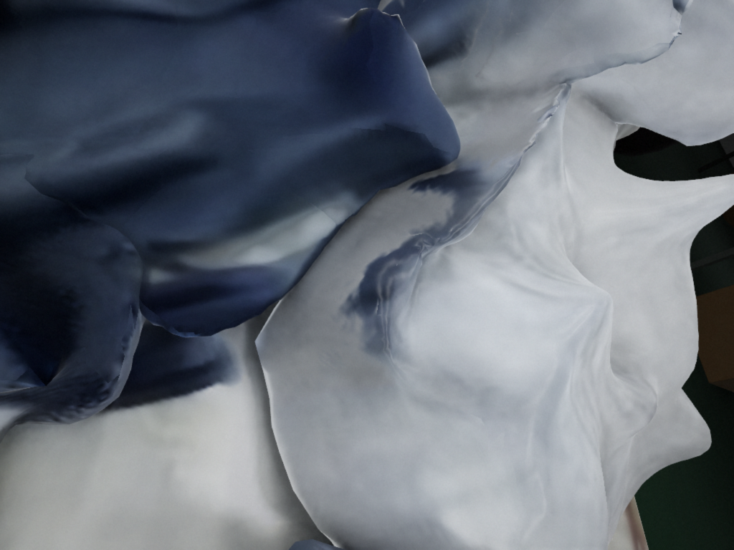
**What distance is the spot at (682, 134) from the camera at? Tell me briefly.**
That's 10.0 inches.

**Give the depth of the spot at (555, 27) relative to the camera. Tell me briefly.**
The camera is 7.4 inches from the spot at (555, 27).

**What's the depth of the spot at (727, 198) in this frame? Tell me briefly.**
It's about 8.5 inches away.

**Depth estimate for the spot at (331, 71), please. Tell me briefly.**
Looks like 7.7 inches.

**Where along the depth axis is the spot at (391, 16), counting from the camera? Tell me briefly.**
It's 7.7 inches away.

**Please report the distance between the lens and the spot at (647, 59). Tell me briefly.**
About 6.9 inches from the camera.

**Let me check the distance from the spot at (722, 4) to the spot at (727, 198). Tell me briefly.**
It's about 3.5 inches.

